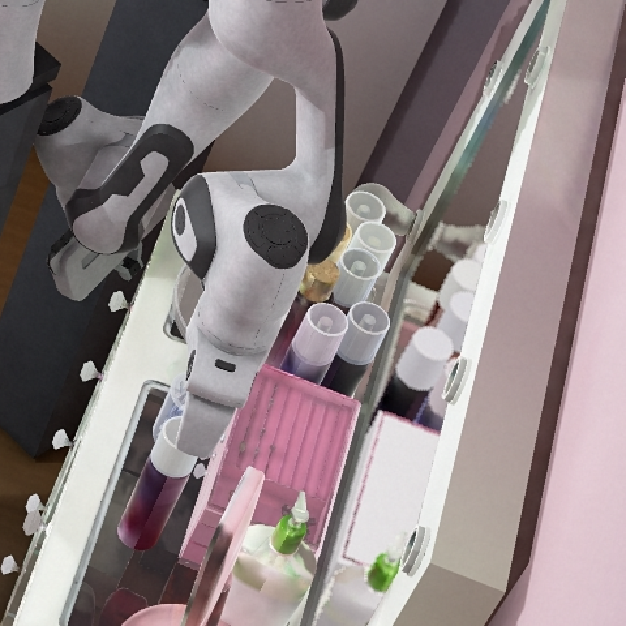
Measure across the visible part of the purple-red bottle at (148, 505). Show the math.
Actual size ≈ 4.7 cm
Edge pixels: (130, 497), (169, 515)
Size in the image = sqrt((169 - 130)^2 + (515 - 497)^2) = 43 px
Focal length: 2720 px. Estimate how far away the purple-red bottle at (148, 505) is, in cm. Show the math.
Distance from the camera = focal length * actual size / size in the image = 2720 * 4.7 / 43 = 297.3 cm
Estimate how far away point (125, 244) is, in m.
3.280
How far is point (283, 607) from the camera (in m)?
2.950
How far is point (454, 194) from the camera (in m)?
3.159
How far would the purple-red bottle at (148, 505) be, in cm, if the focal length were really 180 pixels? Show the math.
Distance from the camera = focal length * actual size / size in the image = 180 * 4.7 / 43 = 19.7 cm
